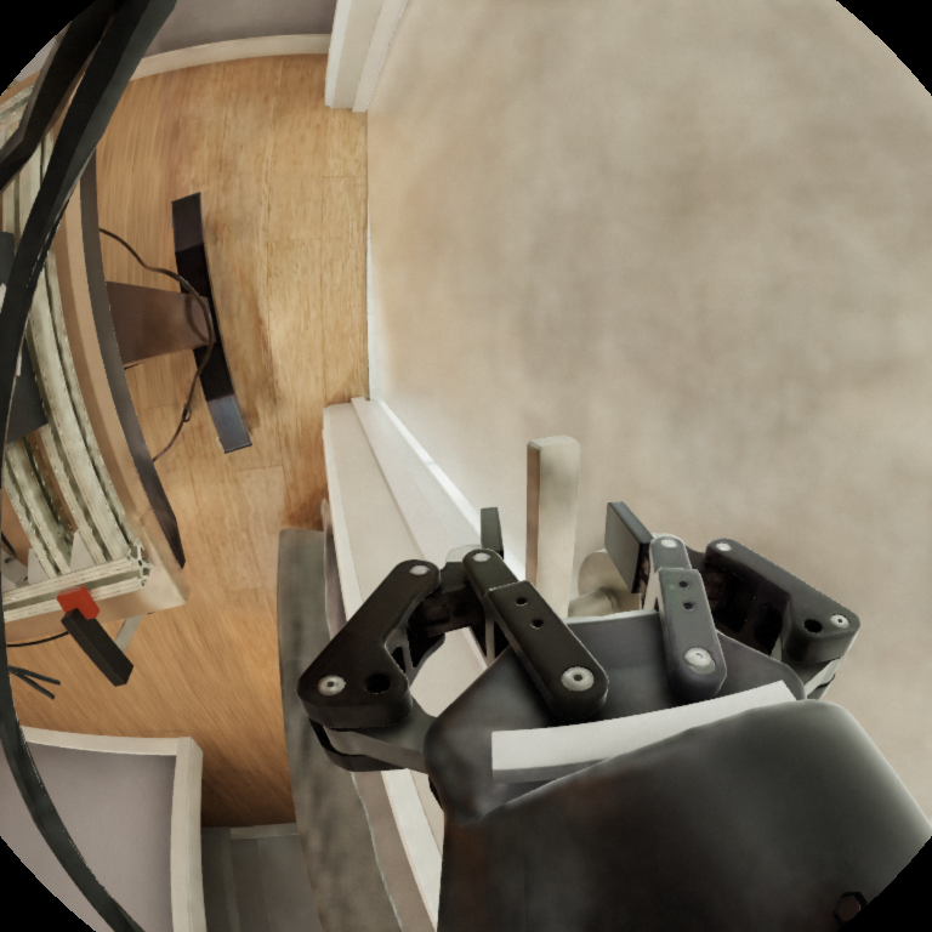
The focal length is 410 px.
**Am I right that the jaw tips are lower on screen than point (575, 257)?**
Yes

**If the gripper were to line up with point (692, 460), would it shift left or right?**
Right

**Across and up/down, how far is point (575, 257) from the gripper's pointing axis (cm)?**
Right: 2.7 centimetres / up: 12.7 centimetres

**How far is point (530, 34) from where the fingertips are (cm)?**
Approximately 32.9 centimetres

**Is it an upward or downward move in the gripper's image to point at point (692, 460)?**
Up

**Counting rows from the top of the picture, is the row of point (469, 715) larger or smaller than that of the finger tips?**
Larger

